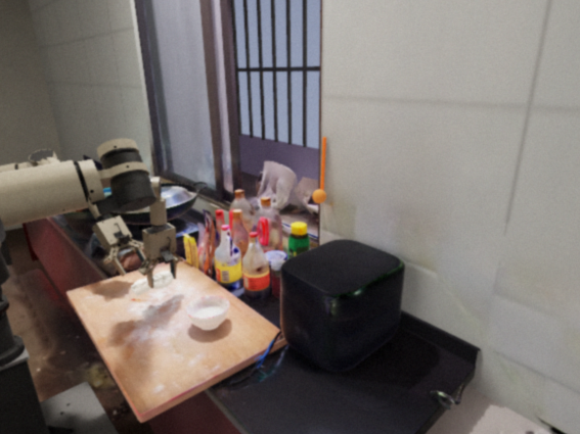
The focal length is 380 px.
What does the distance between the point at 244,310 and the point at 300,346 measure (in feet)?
0.83

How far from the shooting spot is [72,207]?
77.3cm

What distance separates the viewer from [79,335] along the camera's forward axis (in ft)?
7.93

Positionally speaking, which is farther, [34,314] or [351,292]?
[34,314]

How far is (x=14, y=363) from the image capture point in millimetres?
1165

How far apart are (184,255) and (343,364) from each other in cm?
88.9

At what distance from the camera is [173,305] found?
1.20m

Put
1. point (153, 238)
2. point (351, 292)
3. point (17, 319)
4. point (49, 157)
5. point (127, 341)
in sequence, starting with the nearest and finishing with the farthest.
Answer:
point (351, 292)
point (127, 341)
point (153, 238)
point (49, 157)
point (17, 319)

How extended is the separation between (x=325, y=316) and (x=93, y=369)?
70.53 inches

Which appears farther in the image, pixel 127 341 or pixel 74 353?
pixel 74 353

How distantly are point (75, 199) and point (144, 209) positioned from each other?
68.6 centimetres

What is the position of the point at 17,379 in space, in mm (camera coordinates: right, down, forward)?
(-797, 479, 1188)

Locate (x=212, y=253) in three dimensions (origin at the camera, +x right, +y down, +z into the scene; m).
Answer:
(-0.275, 0.132, 1.394)

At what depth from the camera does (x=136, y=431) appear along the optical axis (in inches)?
68.51

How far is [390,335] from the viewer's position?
100.8cm

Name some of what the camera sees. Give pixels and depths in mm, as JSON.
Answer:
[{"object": "black rice cooker", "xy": [329, 306], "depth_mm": 857}, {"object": "black pan", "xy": [170, 214], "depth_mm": 1473}, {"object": "clear bottle", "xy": [259, 288], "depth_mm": 1246}]

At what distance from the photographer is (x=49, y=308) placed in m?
2.71

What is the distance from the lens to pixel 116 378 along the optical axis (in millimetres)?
926
